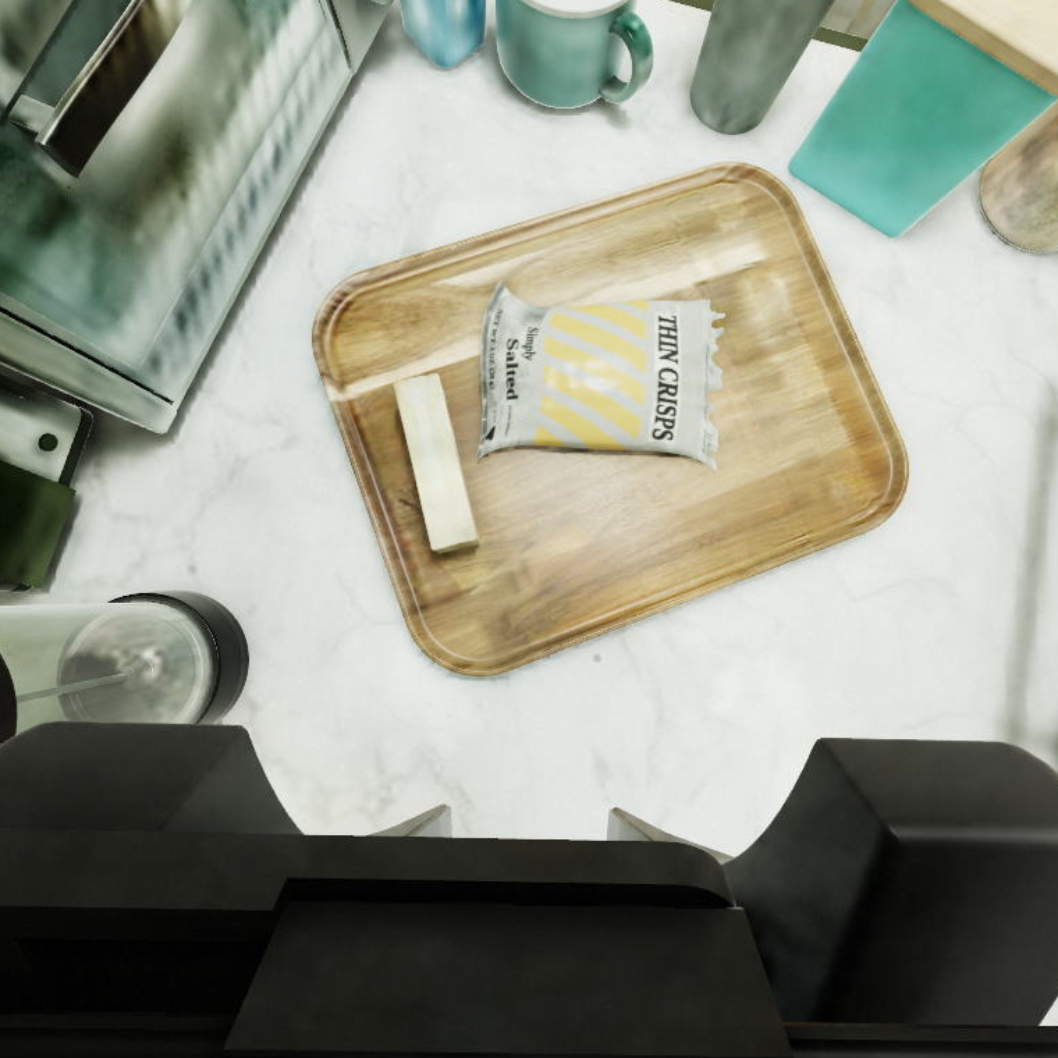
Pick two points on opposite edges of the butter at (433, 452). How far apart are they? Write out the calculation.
Actual span ≈ 12.0 cm
Opposite edges: (415, 377), (456, 549)
Span in pixels = √((456 - 415)² + (549 - 377)²) = 177 px
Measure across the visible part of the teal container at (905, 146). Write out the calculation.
Actual span ≈ 11.3 cm
Opposite edges: (842, 79), (977, 169)
Span in pixels = √((977 - 842)² + (169 - 79)²) = 162 px
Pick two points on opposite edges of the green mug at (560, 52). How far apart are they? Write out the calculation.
Actual span ≈ 12.4 cm
Opposite edges: (498, 52), (654, 52)
Span in pixels = 654 - 498 = 156 px
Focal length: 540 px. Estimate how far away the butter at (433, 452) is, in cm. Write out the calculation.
Distance from the camera = focal length · actual span / span in pixels = 540 · 12.0 / 177 = 36.6 cm
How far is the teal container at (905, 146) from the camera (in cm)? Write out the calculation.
Distance from the camera = focal length · actual span / span in pixels = 540 · 11.3 / 162 = 37.7 cm
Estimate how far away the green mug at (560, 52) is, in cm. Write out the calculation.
Distance from the camera = focal length · actual span / span in pixels = 540 · 12.4 / 156 = 42.9 cm
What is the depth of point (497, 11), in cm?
40.1
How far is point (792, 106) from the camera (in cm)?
45.9
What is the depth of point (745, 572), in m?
0.39
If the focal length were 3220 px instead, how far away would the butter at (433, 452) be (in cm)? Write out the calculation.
Distance from the camera = focal length · actual span / span in pixels = 3220 · 12.0 / 177 = 218.3 cm
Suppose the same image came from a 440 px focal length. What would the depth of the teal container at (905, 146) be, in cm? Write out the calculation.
Distance from the camera = focal length · actual span / span in pixels = 440 · 11.3 / 162 = 30.7 cm
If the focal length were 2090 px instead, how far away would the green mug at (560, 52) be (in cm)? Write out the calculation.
Distance from the camera = focal length · actual span / span in pixels = 2090 · 12.4 / 156 = 166.1 cm
